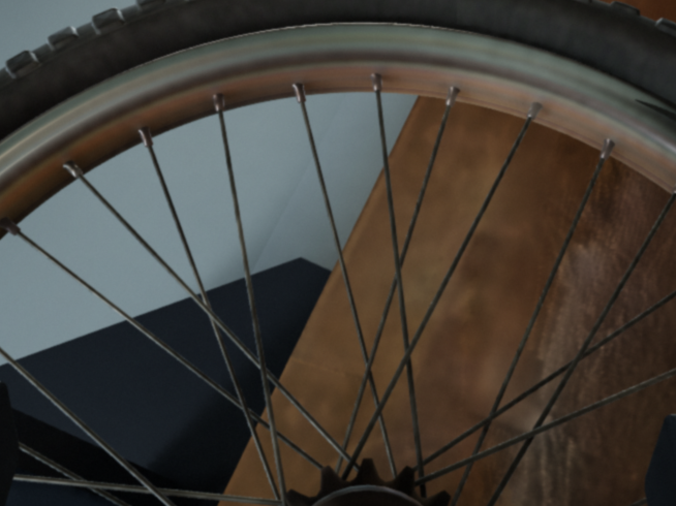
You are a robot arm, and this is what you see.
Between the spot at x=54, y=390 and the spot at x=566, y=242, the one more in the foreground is the spot at x=566, y=242.
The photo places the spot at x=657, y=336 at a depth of 37.2 cm.
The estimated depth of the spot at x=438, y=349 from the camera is 40.4 cm.
